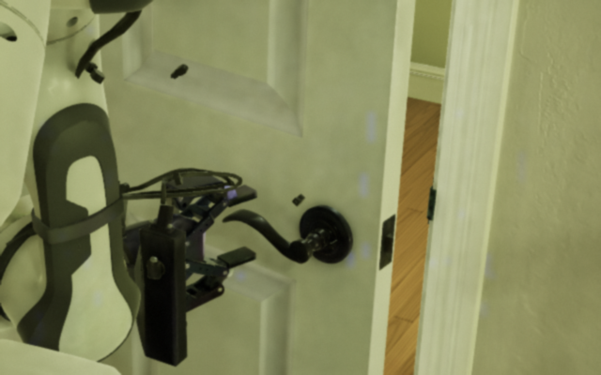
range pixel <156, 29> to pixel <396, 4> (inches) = 12.4
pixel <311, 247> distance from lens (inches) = 45.0
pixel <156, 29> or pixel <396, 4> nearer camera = pixel <396, 4>
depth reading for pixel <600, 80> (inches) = 43.2
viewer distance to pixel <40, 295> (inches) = 34.1
